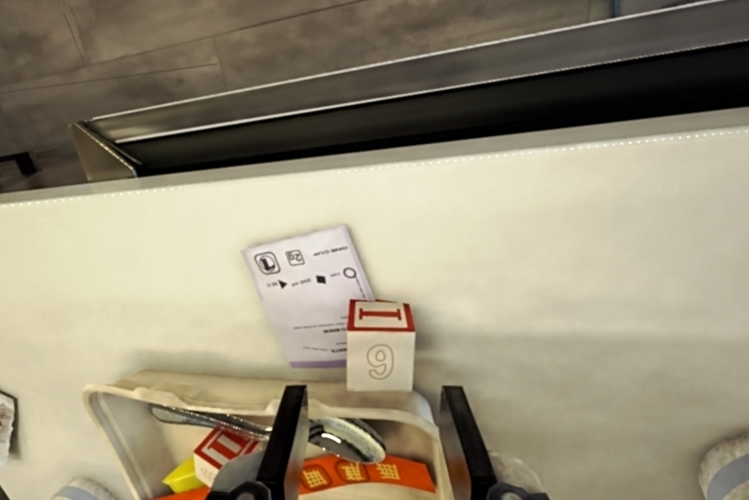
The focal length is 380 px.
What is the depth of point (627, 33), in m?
0.165
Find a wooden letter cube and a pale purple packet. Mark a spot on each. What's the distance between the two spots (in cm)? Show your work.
Wooden letter cube: at (377, 320), depth ≈ 16.8 cm
Pale purple packet: at (313, 266), depth ≈ 18.3 cm
Difference across the image ≈ 3.8 cm
Depth difference = 18.3 - 16.8 = 1.5 cm
Distance = sqrt(difference across the image^2 + depth difference^2) = sqrt(3.8^2 + 1.5^2) = 4.1 cm
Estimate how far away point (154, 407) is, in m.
0.257
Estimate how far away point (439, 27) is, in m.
0.898
